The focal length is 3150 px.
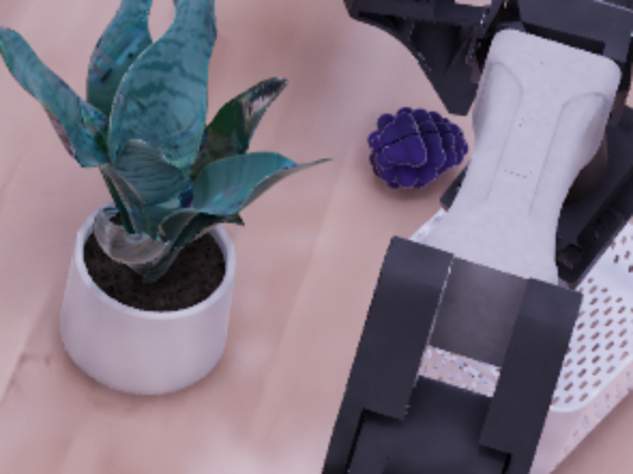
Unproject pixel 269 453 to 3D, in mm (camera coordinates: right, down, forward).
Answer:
(-27, 126, 1839)

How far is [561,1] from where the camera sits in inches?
61.99

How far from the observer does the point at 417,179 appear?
196.6 cm

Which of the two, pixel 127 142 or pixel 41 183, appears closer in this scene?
pixel 127 142

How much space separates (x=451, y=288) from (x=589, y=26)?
0.206 metres

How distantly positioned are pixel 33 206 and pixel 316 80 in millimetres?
217

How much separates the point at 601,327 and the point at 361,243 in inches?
6.19

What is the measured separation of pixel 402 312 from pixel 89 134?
0.430 metres

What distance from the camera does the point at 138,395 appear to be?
6.078ft

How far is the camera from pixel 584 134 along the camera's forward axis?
4.945 ft

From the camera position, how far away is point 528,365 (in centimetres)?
139.5

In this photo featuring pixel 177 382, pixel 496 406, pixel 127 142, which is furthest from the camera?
pixel 177 382

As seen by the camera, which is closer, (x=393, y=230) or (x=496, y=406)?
(x=496, y=406)

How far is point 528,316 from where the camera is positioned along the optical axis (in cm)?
139.0

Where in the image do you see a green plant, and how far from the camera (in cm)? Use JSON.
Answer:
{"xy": [116, 316], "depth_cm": 180.5}

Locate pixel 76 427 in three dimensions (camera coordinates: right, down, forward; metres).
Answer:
(-0.139, 0.110, 1.831)

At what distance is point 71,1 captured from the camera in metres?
2.050

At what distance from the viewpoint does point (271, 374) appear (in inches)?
73.89
